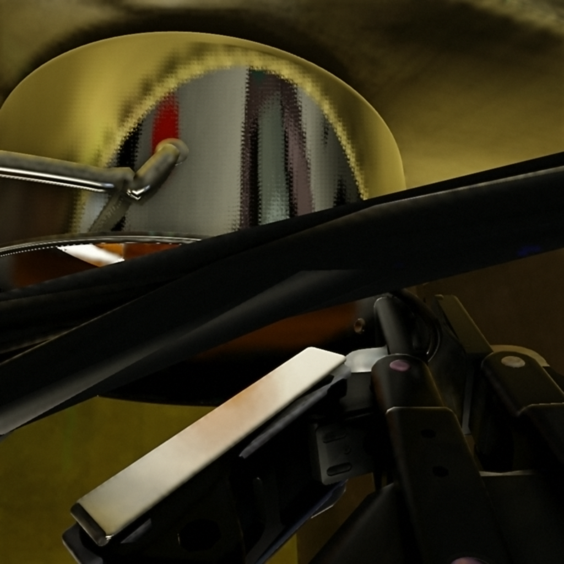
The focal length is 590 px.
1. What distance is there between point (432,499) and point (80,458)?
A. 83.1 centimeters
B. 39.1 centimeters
B
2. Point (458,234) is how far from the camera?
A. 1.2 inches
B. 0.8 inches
A
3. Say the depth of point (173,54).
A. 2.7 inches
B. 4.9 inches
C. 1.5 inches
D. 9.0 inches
B
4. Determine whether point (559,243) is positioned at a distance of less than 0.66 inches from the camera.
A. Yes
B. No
B
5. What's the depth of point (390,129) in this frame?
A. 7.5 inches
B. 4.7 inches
A
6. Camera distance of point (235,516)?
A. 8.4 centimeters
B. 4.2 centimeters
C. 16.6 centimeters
A
